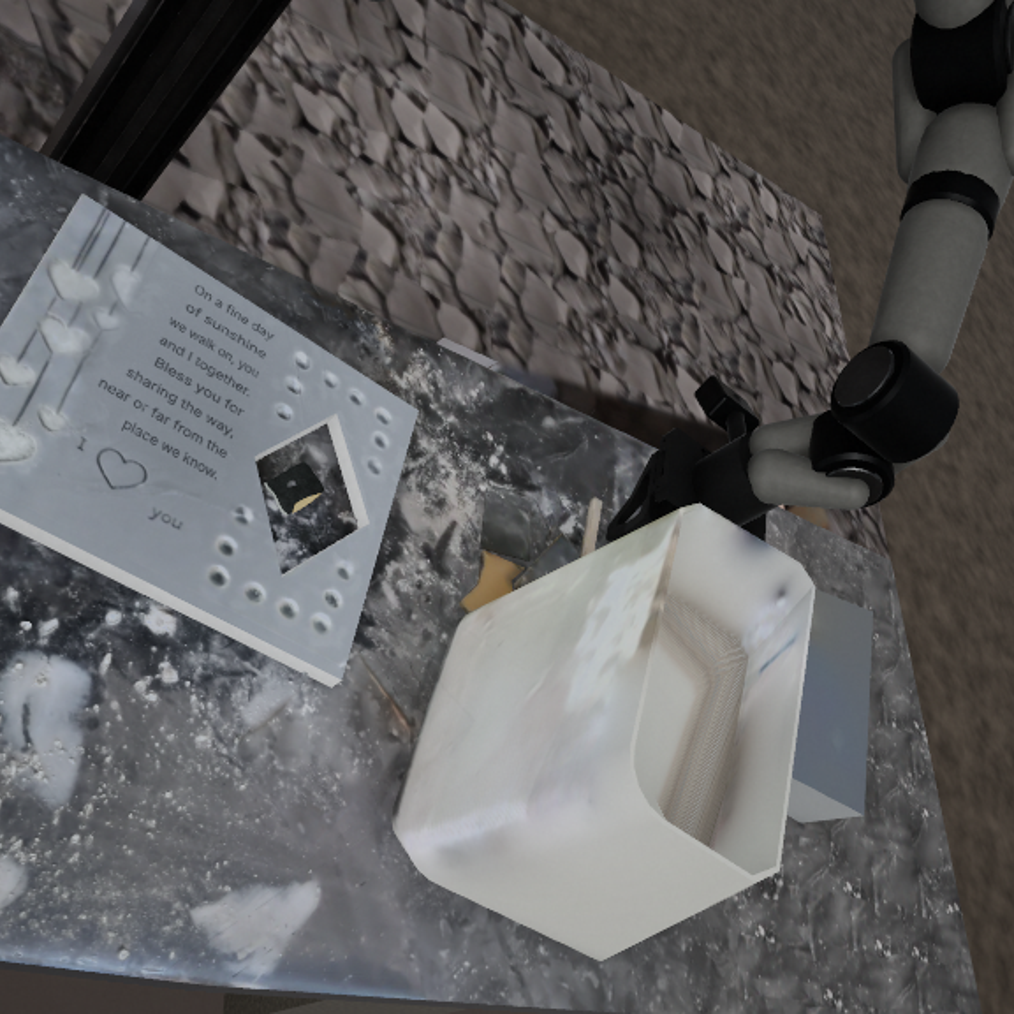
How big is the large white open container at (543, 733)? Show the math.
Physical size ≈ 29.5 cm
Edges: (552, 937), (699, 503)
Size in the image = √((699 − 552)² + (937 − 503)²) = 458 px
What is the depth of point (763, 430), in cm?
85.2
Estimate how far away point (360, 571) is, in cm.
83.4
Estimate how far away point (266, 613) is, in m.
0.77
